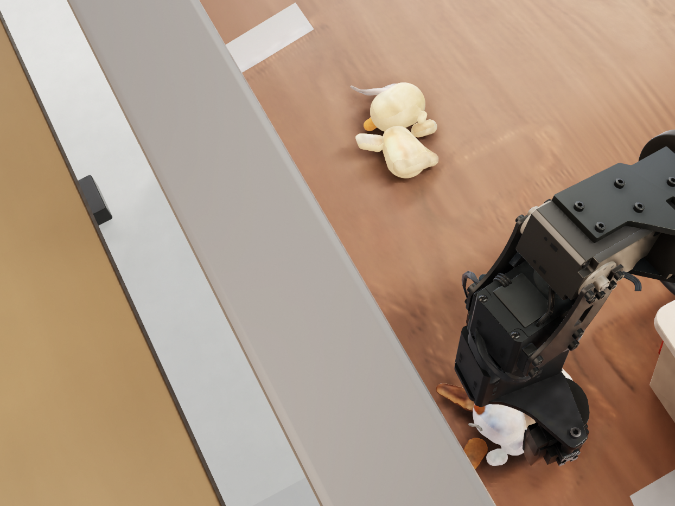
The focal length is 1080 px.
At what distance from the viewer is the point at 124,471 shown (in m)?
0.721

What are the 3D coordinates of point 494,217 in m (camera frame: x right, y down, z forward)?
(0.100, -0.023, 0.690)

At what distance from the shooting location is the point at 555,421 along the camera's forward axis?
1.731 feet

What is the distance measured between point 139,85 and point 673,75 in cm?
41.1

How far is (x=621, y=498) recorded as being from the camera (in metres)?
0.600

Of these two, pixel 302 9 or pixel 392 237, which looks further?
pixel 302 9

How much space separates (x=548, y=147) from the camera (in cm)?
70.7

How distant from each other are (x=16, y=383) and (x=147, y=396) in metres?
0.098

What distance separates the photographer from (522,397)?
53.4 cm

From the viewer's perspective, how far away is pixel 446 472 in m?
0.357

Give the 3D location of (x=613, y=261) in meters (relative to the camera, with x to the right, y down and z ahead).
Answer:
(0.113, 0.003, 0.442)

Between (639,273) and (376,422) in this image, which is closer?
(376,422)

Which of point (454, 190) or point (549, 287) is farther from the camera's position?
point (454, 190)

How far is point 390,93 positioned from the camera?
710mm

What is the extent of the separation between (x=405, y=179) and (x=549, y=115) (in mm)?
105

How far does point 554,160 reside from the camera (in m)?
0.702

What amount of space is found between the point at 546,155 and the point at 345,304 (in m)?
0.352
